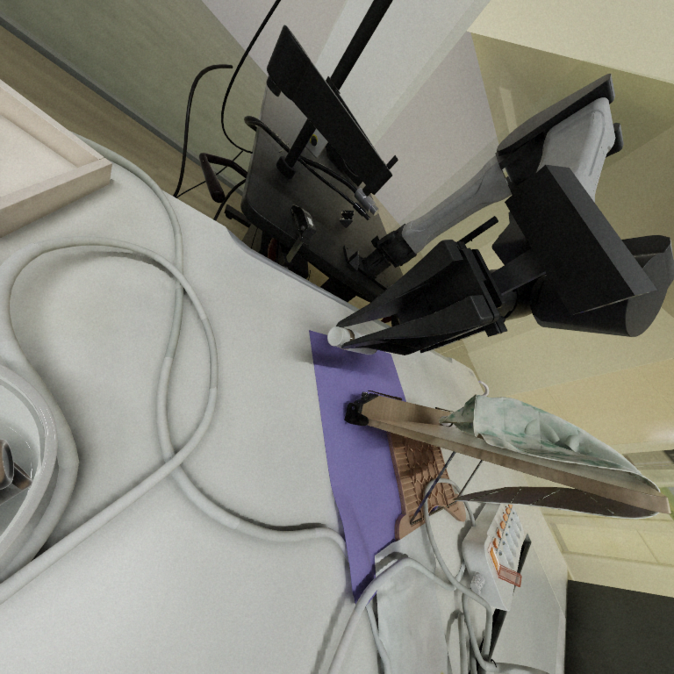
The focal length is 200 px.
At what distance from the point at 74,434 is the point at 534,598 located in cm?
89.6

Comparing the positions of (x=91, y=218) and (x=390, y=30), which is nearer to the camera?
(x=91, y=218)

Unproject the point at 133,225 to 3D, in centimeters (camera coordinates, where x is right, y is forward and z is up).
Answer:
(-22.6, 22.8, 12.4)

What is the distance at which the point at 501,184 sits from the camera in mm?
365

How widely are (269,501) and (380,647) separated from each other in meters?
0.183

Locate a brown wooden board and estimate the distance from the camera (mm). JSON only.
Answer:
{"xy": [421, 444], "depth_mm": 419}

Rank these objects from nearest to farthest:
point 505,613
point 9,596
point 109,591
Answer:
point 9,596 → point 109,591 → point 505,613

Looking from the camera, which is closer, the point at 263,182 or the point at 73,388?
the point at 73,388

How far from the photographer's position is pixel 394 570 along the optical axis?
0.229 m

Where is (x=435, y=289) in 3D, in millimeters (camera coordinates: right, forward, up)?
(89, 185, 43)

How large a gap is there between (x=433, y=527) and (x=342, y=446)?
23.6cm

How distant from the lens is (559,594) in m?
0.582

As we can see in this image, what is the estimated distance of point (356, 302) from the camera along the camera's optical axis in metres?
2.134

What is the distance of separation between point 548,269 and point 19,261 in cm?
34.8

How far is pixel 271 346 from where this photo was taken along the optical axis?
11.11 inches

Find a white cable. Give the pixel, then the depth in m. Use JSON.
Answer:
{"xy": [186, 490], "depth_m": 0.157}

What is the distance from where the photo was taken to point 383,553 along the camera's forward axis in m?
0.250

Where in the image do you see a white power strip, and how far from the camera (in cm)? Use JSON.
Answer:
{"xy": [498, 528], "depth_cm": 41.0}

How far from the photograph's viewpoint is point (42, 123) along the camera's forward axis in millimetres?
186

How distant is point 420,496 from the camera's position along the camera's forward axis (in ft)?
1.147
